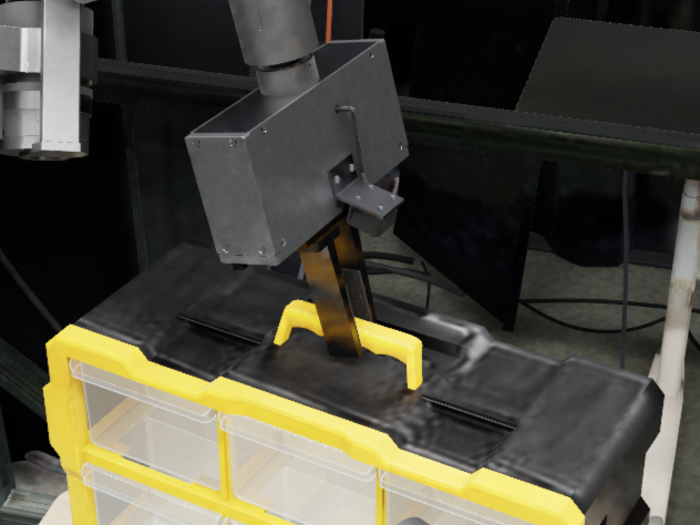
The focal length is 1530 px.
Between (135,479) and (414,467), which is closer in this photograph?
(414,467)

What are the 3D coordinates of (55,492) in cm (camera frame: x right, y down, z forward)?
(-45.1, 35.3, 239.3)

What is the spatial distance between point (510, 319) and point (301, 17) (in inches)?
69.48

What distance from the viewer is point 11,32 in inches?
43.67

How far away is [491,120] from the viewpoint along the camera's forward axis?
1.800 m

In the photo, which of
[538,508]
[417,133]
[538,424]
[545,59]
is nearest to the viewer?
[538,508]

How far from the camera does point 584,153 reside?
5.847 ft

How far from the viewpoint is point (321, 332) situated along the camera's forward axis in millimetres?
1021

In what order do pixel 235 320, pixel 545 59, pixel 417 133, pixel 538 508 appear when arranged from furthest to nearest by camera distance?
pixel 545 59 → pixel 417 133 → pixel 235 320 → pixel 538 508

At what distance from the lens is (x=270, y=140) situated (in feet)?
2.941

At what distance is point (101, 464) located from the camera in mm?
1099

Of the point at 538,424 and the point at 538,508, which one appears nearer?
the point at 538,508

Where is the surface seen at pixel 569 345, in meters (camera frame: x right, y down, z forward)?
(0.392, 0.147, 2.719)

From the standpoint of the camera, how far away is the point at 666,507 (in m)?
2.300

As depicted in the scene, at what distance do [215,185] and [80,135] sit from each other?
0.264 meters

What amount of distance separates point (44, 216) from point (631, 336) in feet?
3.562

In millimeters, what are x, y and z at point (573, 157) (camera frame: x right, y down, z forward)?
(262, -123, 1789)

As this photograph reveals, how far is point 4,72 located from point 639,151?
87.1cm

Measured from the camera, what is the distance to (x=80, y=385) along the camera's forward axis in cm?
107.9

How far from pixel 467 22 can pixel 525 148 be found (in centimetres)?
80.8

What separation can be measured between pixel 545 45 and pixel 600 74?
0.378 feet

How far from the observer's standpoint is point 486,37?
2.523m

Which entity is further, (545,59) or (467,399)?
(545,59)
